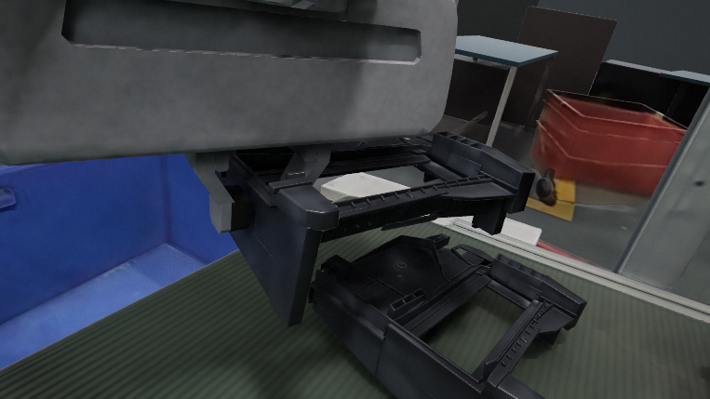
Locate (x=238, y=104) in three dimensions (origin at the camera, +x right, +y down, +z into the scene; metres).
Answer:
(-0.045, -0.037, 0.161)

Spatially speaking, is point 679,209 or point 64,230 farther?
point 64,230

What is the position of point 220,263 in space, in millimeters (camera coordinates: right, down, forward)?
(-132, 63, 404)

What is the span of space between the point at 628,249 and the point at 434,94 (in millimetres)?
394

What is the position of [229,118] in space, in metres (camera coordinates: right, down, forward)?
(-0.049, -0.032, 0.162)

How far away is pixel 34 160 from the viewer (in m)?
0.134

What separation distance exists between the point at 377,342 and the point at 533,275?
0.553 ft

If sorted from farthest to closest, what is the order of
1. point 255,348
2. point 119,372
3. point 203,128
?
point 255,348, point 119,372, point 203,128

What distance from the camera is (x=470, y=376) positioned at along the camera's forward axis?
240mm

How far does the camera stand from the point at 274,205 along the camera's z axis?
0.177 m

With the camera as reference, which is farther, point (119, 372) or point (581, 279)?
point (581, 279)

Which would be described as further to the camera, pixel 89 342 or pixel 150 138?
pixel 89 342

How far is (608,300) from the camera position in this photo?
0.430 m

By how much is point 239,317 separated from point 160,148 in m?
0.221

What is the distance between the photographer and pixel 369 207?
208 millimetres

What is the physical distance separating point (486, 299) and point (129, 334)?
1.024ft

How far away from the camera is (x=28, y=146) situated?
0.130 metres

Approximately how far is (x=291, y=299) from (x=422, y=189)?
9.8cm

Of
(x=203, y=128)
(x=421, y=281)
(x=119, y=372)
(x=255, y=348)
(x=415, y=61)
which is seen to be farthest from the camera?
(x=421, y=281)

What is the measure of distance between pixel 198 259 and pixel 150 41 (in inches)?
42.50

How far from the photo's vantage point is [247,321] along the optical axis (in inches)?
13.30

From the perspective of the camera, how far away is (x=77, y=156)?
5.51 inches

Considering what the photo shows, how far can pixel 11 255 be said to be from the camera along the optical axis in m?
0.828
